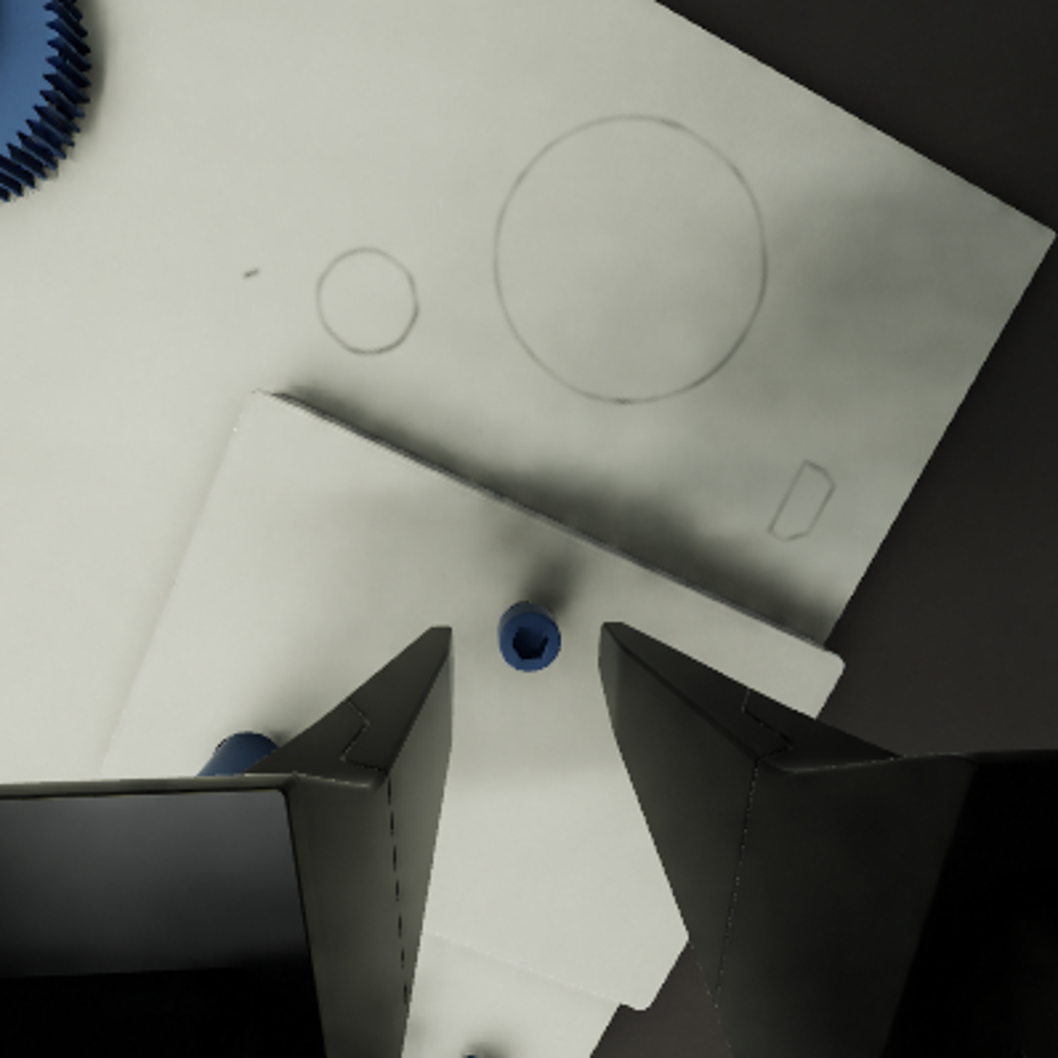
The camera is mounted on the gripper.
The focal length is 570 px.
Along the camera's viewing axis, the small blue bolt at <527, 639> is 120 millimeters out.
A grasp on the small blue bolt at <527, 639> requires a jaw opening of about 14 millimeters.
